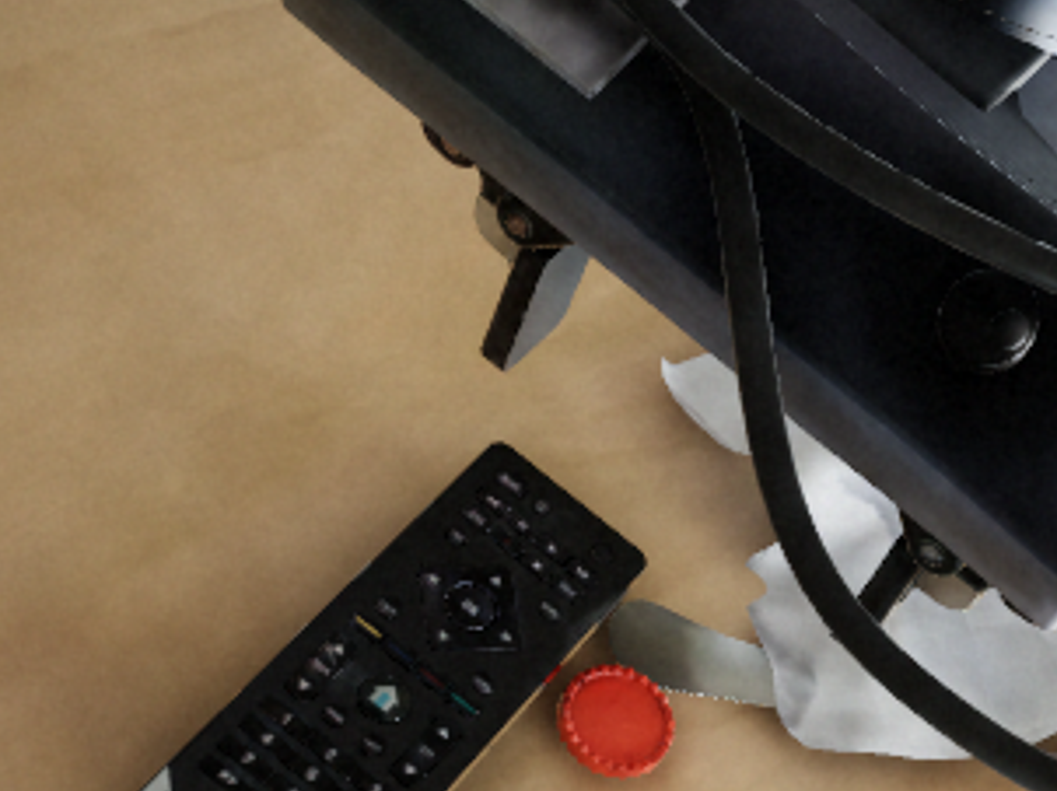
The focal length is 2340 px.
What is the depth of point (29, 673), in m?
0.579
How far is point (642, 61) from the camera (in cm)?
29.5
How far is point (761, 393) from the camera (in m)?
0.281
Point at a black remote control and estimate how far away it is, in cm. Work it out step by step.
Position in the image: (502, 589)
Edge pixels: (297, 637), (458, 780)
Apparent span = sqrt((458 - 297)**2 + (780 - 637)**2) = 215 px
Real span ~ 5.4 cm
Distance = focal length * real span / apparent span = 2340 * 5.4 / 215 = 58.8 cm
